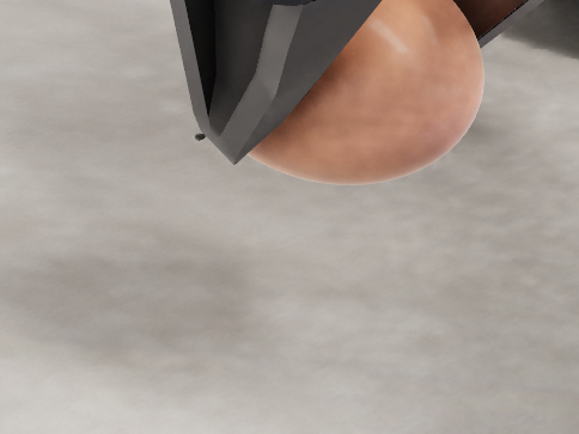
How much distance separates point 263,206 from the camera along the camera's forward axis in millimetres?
384

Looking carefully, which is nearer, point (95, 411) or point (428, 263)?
point (95, 411)

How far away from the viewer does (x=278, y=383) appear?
1.067 feet

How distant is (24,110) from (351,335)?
0.128 m

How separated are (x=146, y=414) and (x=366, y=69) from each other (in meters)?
0.069

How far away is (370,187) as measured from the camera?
388mm

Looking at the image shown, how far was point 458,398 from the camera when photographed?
1.040 ft

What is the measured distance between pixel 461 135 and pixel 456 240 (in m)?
0.047

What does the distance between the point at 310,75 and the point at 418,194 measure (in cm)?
9.6

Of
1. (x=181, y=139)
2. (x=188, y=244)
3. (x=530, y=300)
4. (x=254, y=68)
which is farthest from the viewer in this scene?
(x=181, y=139)

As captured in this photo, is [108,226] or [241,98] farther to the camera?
[108,226]

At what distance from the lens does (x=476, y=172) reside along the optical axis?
391 mm

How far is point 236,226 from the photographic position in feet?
1.236

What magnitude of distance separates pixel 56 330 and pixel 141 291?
19mm

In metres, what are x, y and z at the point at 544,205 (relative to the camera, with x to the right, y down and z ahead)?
(0.051, -0.002, 0.376)

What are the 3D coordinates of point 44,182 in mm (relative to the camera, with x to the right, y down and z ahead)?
(-52, -7, 400)

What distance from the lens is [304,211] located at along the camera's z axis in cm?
38.1

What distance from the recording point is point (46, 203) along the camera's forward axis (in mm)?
391

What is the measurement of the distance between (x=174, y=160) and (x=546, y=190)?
81 millimetres

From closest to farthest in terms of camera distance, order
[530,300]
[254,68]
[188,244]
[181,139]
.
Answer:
[254,68], [530,300], [188,244], [181,139]

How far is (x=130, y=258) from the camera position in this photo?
0.368 meters

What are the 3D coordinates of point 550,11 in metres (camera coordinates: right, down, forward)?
(0.065, -0.051, 0.466)

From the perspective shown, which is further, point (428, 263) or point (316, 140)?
point (428, 263)
